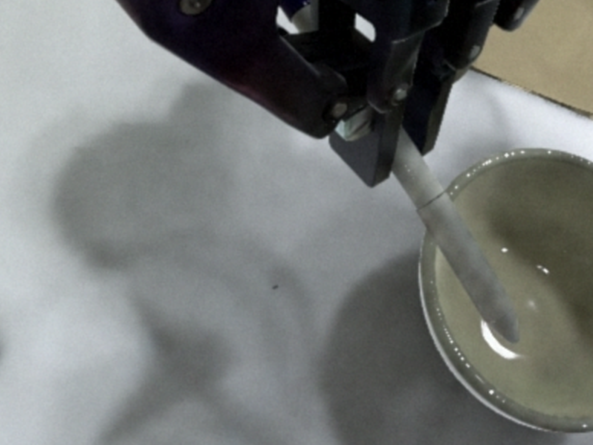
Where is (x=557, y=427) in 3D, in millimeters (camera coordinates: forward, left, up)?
(170, -95, -78)

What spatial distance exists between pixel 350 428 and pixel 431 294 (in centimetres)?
8.1

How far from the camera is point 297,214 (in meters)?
0.284

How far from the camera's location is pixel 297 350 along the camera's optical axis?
0.249 m

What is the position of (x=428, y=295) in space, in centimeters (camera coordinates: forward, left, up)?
(19.5, -5.0, -2.8)

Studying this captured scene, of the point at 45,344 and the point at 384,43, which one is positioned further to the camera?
the point at 45,344

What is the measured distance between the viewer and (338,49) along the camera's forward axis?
0.112m

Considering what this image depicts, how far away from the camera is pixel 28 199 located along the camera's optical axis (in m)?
0.286

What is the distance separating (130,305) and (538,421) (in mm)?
195

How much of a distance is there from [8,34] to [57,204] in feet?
0.582

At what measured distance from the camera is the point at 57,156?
30.1cm

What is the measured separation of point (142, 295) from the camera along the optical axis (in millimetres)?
261

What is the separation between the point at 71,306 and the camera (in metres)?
0.257

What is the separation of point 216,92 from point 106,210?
0.103m

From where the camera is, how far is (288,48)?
0.274ft

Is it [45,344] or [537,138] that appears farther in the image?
[537,138]

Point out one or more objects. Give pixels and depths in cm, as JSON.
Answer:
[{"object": "white pen", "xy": [431, 191], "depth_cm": 14.8}]

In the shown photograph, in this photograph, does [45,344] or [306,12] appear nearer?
[306,12]
